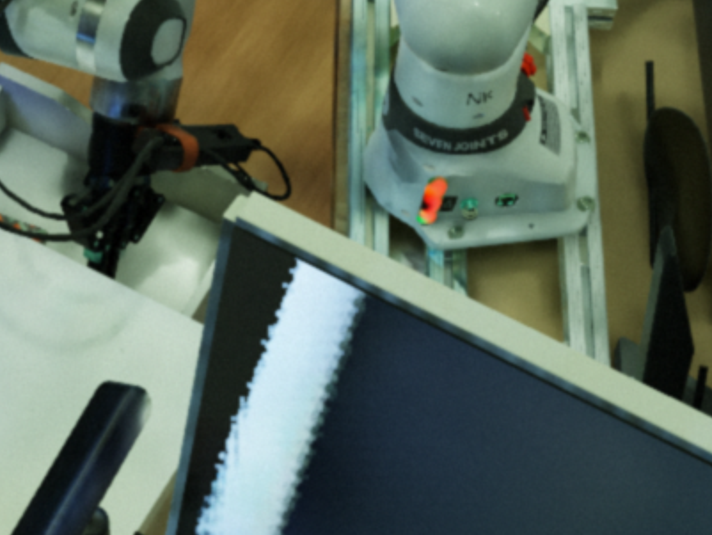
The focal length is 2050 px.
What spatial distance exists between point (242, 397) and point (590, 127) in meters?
0.995

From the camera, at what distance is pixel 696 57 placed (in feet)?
6.970

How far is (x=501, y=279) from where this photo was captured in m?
1.962

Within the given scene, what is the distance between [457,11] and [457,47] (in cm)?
3.0

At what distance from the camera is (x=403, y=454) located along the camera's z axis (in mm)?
1061

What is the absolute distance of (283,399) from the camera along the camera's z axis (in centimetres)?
107.7

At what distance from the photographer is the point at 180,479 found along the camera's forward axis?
46.25 inches

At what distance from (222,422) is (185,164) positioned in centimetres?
88.5

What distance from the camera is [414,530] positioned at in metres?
1.100

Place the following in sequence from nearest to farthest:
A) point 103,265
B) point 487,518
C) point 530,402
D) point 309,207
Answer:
point 530,402 → point 487,518 → point 103,265 → point 309,207

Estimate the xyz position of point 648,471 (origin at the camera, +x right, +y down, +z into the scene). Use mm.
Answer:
(139, 97, 982)

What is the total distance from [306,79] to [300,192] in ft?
0.670

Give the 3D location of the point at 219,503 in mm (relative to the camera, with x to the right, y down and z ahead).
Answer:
(-78, 134, 1170)

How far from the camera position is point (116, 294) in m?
1.963

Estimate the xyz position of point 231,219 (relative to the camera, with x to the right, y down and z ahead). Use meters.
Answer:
(-0.061, -0.023, 1.004)

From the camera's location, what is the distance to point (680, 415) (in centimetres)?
96.4

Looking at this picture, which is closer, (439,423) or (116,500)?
(439,423)

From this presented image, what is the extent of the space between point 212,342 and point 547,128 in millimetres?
882

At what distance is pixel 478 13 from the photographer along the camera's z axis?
159.6 cm

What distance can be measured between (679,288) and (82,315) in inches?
22.59

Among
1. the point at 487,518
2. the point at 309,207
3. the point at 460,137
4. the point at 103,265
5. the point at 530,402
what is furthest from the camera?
the point at 309,207

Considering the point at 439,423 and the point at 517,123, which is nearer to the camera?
the point at 439,423

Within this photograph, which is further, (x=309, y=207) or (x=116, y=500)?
(x=309, y=207)
